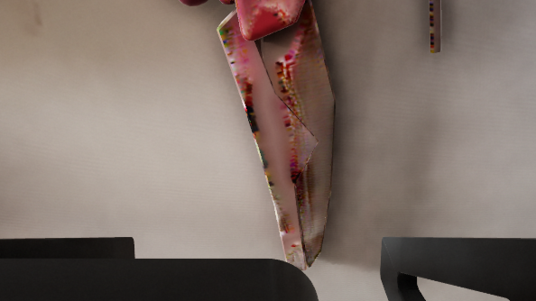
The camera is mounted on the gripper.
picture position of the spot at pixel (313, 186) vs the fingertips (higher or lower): Higher.
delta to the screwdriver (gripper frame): Right: 2.2 in; up: 2.9 in; forward: 0.2 in.
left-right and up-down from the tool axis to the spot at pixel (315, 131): Right: 0.8 in; up: 1.6 in.
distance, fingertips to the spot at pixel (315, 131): 1.8 in.
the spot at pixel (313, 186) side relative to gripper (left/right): Right.
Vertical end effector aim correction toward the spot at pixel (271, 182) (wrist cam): Up.
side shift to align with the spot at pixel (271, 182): Right: 0.2 in.
